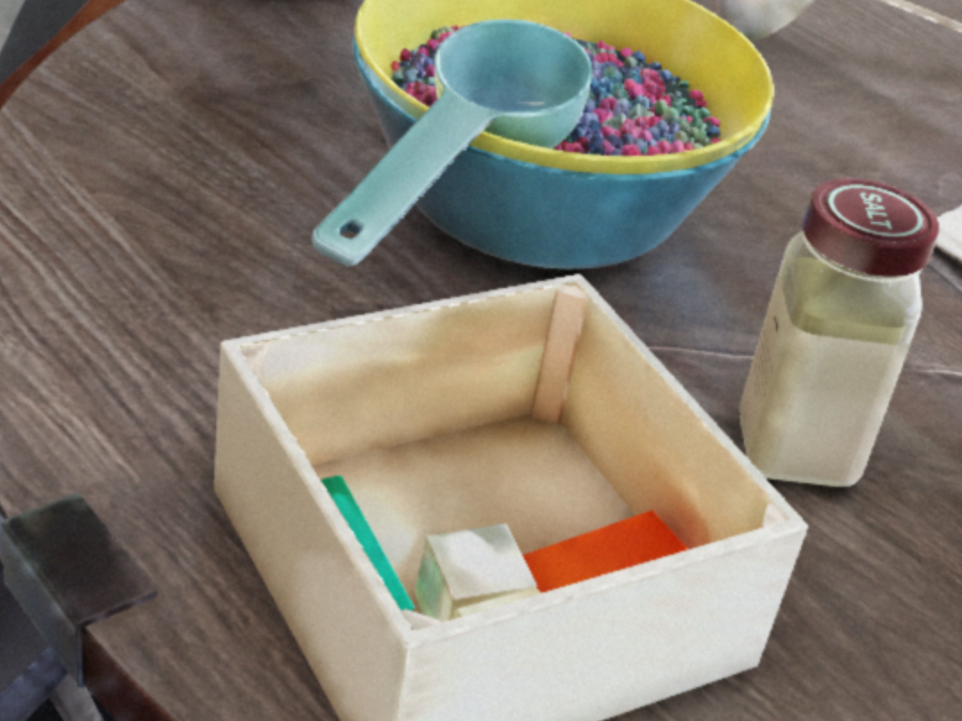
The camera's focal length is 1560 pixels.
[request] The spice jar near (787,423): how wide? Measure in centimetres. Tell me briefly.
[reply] Roughly 5.3 cm.
